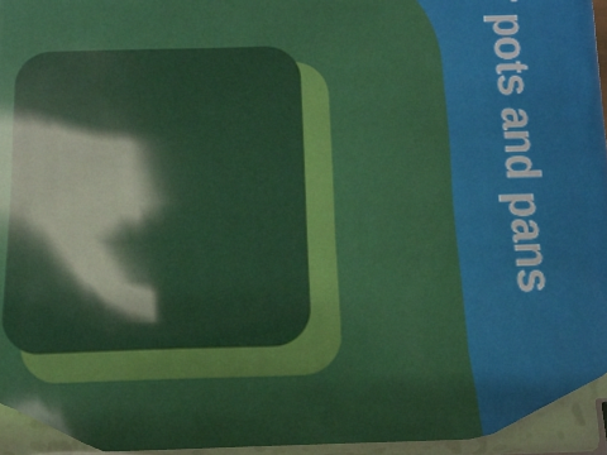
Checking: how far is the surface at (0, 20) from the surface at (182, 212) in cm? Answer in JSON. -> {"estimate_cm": 3.1}
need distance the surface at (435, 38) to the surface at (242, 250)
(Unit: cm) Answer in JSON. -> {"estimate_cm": 3.3}
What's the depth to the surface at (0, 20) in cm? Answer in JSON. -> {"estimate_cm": 9.7}
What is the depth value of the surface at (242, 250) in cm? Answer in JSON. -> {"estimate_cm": 9.2}
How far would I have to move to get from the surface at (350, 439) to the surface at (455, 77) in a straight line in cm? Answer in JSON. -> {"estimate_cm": 4.2}
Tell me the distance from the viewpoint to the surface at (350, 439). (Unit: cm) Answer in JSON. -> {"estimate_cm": 8.8}
